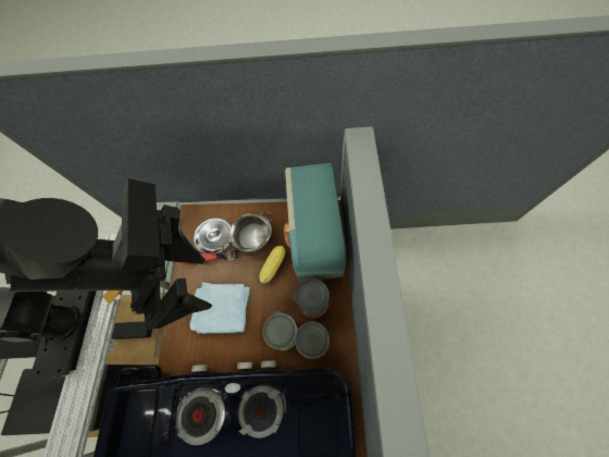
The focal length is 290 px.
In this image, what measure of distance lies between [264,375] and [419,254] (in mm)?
1081

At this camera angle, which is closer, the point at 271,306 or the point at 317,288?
the point at 317,288

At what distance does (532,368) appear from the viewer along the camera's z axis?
3.666ft

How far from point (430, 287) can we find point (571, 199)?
3.017 ft

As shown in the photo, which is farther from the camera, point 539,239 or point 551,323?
point 539,239

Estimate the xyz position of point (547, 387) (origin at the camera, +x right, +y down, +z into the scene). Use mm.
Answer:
(973, 639, 1083)

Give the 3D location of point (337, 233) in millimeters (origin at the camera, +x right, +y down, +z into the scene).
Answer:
(60, 10, 503)

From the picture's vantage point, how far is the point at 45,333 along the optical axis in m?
0.544

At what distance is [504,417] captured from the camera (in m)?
1.055

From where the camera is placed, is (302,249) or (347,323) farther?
(347,323)

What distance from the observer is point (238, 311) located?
0.596 meters

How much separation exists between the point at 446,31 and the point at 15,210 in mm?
792

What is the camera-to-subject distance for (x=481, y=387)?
1.104 metres

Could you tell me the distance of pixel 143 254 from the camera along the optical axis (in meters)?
0.261

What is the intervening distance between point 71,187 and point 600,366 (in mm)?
2758

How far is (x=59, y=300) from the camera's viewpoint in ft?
2.040

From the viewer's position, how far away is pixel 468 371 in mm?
1134
